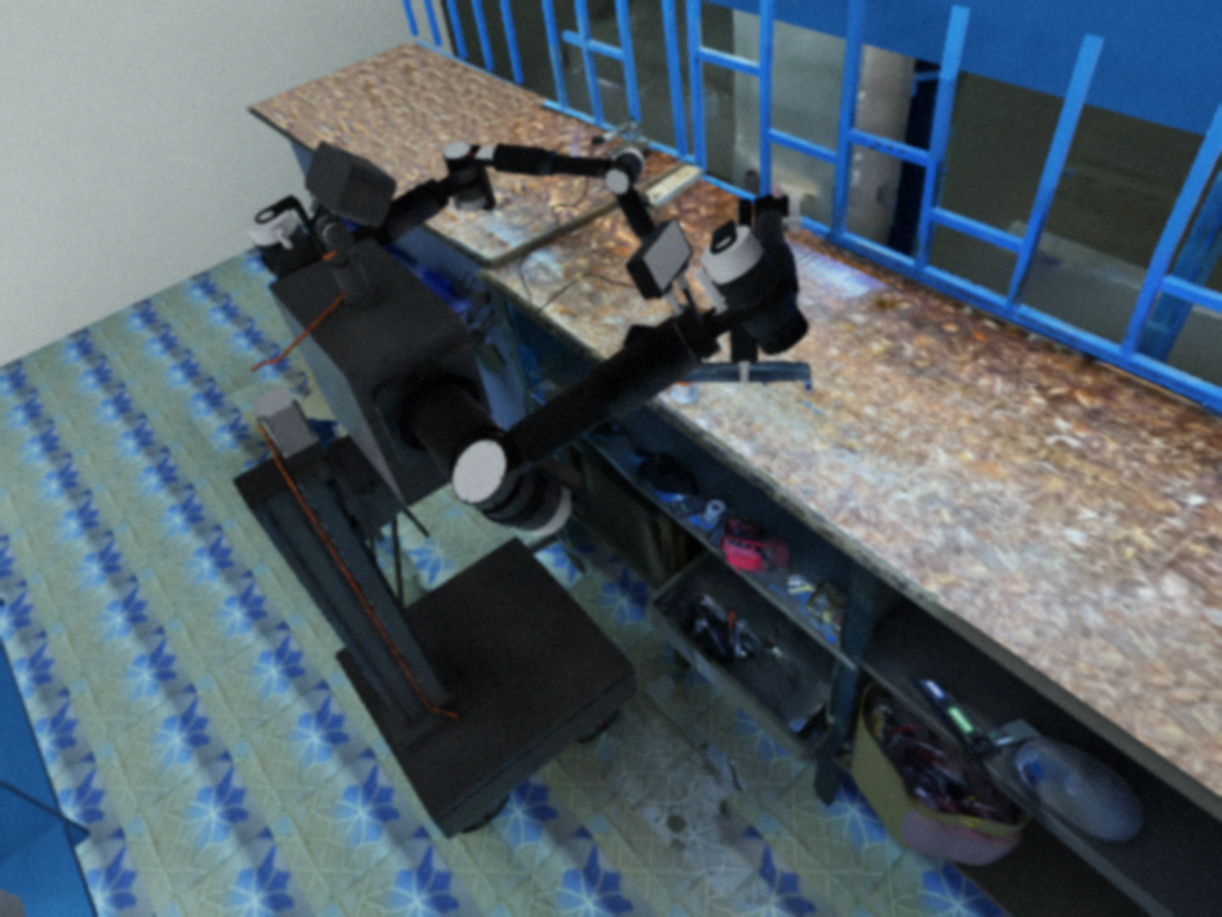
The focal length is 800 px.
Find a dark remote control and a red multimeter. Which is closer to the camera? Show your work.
Dark remote control: pixel (795, 371), depth ≈ 136.4 cm
Red multimeter: pixel (749, 553), depth ≈ 157.6 cm
Depths: 136.4 < 157.6
Answer: dark remote control
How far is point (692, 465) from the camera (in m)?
1.798
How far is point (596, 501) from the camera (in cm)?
207.5
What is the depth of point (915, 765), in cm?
140.9
